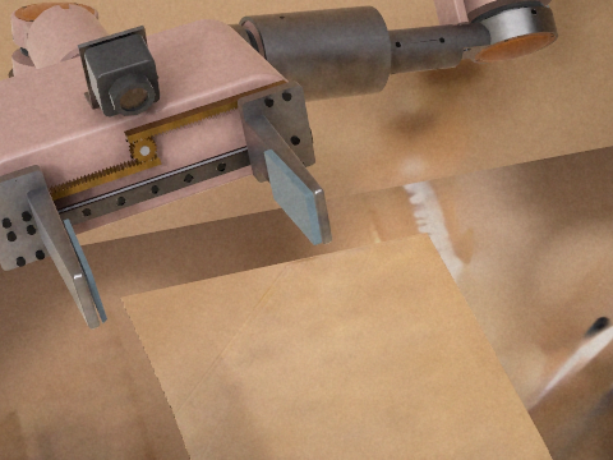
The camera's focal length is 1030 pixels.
* **the spot at pixel 26,65 distance to camera:** 59.2 centimeters
* **range to the spot at pixel 507,165:** 178.7 centimeters
* **range to the spot at pixel 192,41:** 47.5 centimeters
* **the spot at pixel 206,217 distance from lens:** 185.0 centimeters
* **the spot at pixel 235,357 depth estimate:** 95.5 centimeters
* **lens-to-spot at pixel 213,289 distance:** 110.1 centimeters
